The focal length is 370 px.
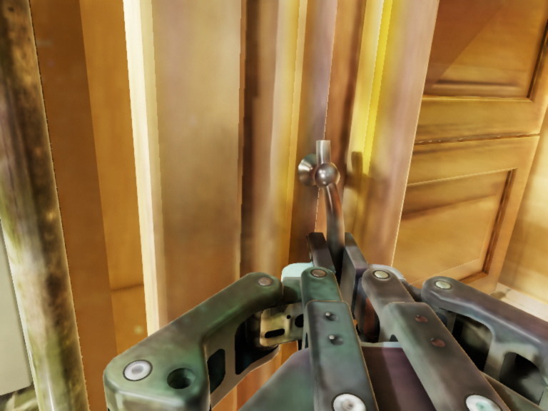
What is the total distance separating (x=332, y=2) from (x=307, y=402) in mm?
136

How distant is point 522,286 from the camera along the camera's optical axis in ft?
2.746

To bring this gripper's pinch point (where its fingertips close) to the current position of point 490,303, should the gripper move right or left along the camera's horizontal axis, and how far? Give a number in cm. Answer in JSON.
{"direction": "right", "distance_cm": 4.0}

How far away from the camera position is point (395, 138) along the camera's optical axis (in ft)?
0.592

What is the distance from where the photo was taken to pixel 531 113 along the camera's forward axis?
24.55 inches

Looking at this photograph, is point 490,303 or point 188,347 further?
point 490,303

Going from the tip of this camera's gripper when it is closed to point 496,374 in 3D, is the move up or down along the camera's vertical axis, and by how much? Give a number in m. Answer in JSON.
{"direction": "down", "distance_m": 0.028}

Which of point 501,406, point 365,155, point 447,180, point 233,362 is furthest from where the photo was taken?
point 447,180

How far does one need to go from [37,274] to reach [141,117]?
0.223 m

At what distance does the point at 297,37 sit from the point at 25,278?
0.266m

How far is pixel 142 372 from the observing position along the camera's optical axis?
0.081m

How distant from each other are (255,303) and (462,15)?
506mm

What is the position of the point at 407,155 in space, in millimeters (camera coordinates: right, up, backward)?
(68, 26, -189)

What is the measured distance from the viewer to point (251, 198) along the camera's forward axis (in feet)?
0.517

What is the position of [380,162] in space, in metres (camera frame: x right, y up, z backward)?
(0.052, 0.021, -0.180)

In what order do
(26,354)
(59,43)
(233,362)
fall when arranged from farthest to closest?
(26,354), (59,43), (233,362)

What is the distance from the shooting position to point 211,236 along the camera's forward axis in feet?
0.468

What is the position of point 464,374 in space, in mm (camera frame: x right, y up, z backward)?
(40, -36, -78)

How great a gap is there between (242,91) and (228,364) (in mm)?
90

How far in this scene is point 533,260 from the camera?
81.1cm

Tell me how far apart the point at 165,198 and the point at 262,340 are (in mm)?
58

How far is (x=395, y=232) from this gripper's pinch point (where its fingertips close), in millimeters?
54

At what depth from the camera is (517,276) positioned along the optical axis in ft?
2.767

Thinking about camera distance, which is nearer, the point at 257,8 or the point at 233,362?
the point at 233,362

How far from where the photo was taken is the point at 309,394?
80mm

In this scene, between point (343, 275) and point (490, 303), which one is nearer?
point (490, 303)

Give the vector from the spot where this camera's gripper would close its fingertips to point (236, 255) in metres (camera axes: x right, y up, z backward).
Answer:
(-0.040, 0.001, 0.019)
